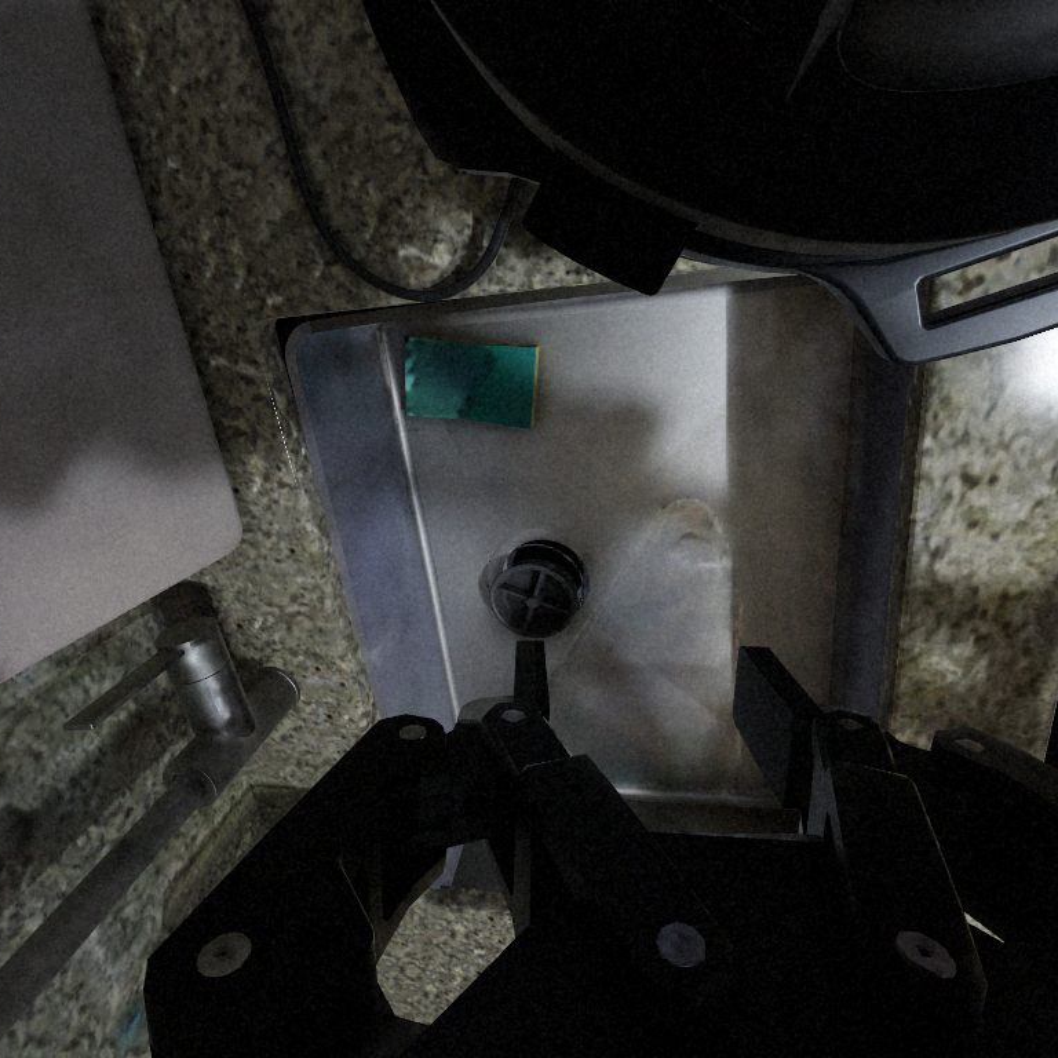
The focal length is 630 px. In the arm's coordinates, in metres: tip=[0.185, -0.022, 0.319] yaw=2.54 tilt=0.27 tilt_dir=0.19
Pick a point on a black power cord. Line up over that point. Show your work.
Black power cord: pixel (336, 250)
Spot straight below the gripper: (653, 393)
Offset right in the picture ≈ -0.190 m
Offset up in the picture ≈ 0.102 m
Picture right, in the arm's axes = (cos(yaw), sin(yaw)) = (cos(2.54), sin(2.54)) = (-0.824, 0.566)
Picture up, in the arm's axes = (-sin(yaw), cos(yaw)) = (-0.566, -0.824)
Move = offset right * picture right + offset up * picture up = -0.190 * (-0.824, 0.566) + 0.102 * (-0.566, -0.824) = (0.099, -0.192) m
New position = tip + move = (0.185, -0.022) + (0.099, -0.192) = (0.284, -0.214) m
Distance to move = sqrt(0.099^2 + (-0.192)^2) = 0.216 m
Lined up before the move (within 0.02 m)? 0.216 >= 0.02, so no
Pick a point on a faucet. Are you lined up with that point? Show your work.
Faucet: pixel (236, 715)
Spot straight below the gripper: (653, 393)
Offset right in the picture ≈ -0.267 m
Offset up in the picture ≈ -0.201 m
Picture right, in the arm's axes = (cos(yaw), sin(yaw)) = (cos(2.54), sin(2.54)) = (-0.824, 0.566)
Picture up, in the arm's axes = (-sin(yaw), cos(yaw)) = (-0.566, -0.824)
Move = offset right * picture right + offset up * picture up = -0.267 * (-0.824, 0.566) + (-0.201) * (-0.566, -0.824) = (0.334, 0.015) m
New position = tip + move = (0.185, -0.022) + (0.334, 0.015) = (0.519, -0.007) m
Distance to move = sqrt(0.334^2 + 0.015^2) = 0.334 m
Lined up (within 0.02 m)? 0.334 >= 0.02, so no
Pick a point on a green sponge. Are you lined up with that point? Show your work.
Green sponge: pixel (488, 368)
Spot straight below the gripper: (653, 393)
Offset right in the picture ≈ -0.135 m
Offset up in the picture ≈ 0.016 m
Picture right, in the arm's axes = (cos(yaw), sin(yaw)) = (cos(2.54), sin(2.54)) = (-0.824, 0.566)
Picture up, in the arm's axes = (-sin(yaw), cos(yaw)) = (-0.566, -0.824)
Move = offset right * picture right + offset up * picture up = -0.135 * (-0.824, 0.566) + 0.016 * (-0.566, -0.824) = (0.102, -0.090) m
New position = tip + move = (0.185, -0.022) + (0.102, -0.090) = (0.287, -0.112) m
Distance to move = sqrt(0.102^2 + (-0.090)^2) = 0.136 m
Lined up (within 0.02 m)? 0.136 >= 0.02, so no
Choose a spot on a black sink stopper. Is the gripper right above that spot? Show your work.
Black sink stopper: pixel (524, 595)
Spot straight below the gripper: (653, 393)
Offset right in the picture ≈ -0.100 m
Offset up in the picture ≈ -0.194 m
Picture right, in the arm's axes = (cos(yaw), sin(yaw)) = (cos(2.54), sin(2.54)) = (-0.824, 0.566)
Picture up, in the arm's axes = (-sin(yaw), cos(yaw)) = (-0.566, -0.824)
Move = offset right * picture right + offset up * picture up = -0.100 * (-0.824, 0.566) + (-0.194) * (-0.566, -0.824) = (0.192, 0.103) m
New position = tip + move = (0.185, -0.022) + (0.192, 0.103) = (0.377, 0.081) m
Distance to move = sqrt(0.192^2 + 0.103^2) = 0.218 m
Lined up (within 0.02 m)? 0.218 >= 0.02, so no
